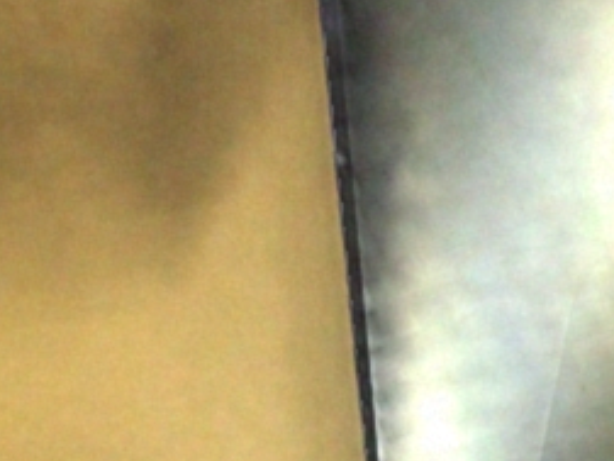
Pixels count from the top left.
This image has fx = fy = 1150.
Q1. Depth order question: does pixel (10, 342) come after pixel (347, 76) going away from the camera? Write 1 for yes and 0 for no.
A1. 1

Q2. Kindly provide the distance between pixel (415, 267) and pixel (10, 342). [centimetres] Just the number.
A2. 6.4

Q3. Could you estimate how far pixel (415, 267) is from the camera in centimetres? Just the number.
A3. 10.4

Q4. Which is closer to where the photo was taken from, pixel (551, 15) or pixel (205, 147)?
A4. pixel (551, 15)

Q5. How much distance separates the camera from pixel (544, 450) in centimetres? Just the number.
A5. 11.4

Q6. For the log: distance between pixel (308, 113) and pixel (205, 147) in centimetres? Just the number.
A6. 1.2

